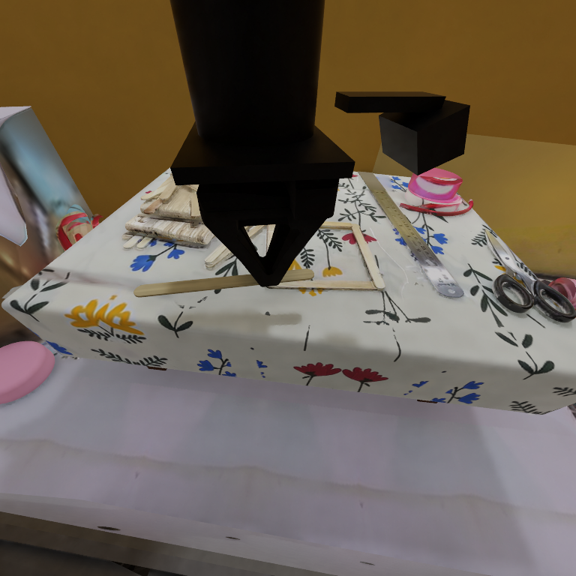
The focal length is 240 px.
Say which is nearer to the lens: the wooden popsicle stick seen at (241, 280) or the black handled scissors seen at (537, 289).
=> wooden popsicle stick
Say which is nearer to the lens: the steel ruler seen at (392, 210) or the surface at (219, 138).
=> surface at (219, 138)
Find the distance between the steel ruler seen at (392, 210) and the black handled scissors seen at (537, 289). Give it in cm. Number only.
=> 19.0
How far off is the surface at (373, 572) from whoever took this picture (cm)? Number only.
=> 10.8
Which of these two is further from the camera: the surface at (306, 275), the surface at (274, 157)?
=> surface at (306, 275)
Find the distance between the surface at (275, 113) and the camera. Give it in cm. Number only.
=> 9.2
What's the distance from my viewpoint to the surface at (253, 124) (cm)? Number only.
=> 9.3
How long would a straight line from the wooden popsicle stick seen at (241, 280) to the surface at (202, 541) be (cm)? Number only.
=> 14.4
